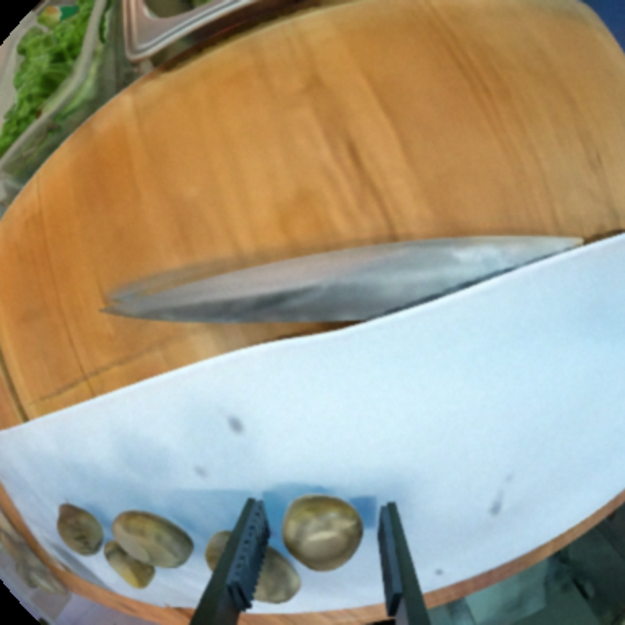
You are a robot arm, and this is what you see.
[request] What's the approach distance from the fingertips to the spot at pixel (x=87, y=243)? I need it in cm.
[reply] 0.9 centimetres.
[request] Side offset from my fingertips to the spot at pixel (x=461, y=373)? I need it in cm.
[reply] Right 5.6 centimetres.
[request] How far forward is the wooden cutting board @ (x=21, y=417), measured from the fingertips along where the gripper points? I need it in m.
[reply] 0.007 metres.
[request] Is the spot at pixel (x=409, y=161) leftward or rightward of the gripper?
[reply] Right.
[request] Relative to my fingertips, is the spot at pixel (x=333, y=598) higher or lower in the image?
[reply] Lower.
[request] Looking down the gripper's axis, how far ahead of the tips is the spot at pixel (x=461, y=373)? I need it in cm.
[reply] 0.8 centimetres.
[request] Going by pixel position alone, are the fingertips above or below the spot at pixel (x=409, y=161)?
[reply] Below.
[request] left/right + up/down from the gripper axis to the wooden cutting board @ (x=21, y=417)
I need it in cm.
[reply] Left 22.2 centimetres, then up 1.7 centimetres.
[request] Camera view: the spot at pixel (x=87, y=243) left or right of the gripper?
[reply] Left.
